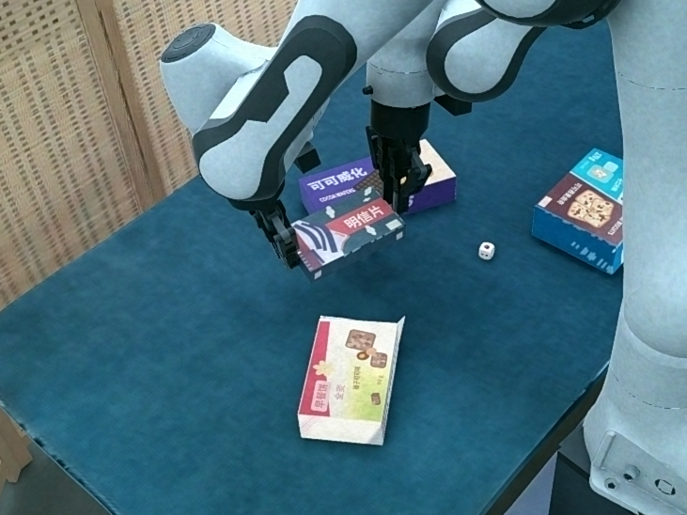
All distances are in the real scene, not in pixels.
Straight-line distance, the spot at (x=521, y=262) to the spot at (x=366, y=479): 0.4 meters.
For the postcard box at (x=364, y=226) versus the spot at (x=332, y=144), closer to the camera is the postcard box at (x=364, y=226).
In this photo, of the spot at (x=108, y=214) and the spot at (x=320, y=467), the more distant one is the spot at (x=108, y=214).
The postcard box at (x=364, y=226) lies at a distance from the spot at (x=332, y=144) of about 0.3 meters.
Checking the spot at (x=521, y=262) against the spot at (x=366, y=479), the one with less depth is the spot at (x=366, y=479).
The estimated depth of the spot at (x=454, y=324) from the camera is 1.2 meters.
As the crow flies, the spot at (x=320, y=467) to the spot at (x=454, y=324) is 0.3 meters.
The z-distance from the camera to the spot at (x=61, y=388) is 1.2 meters.
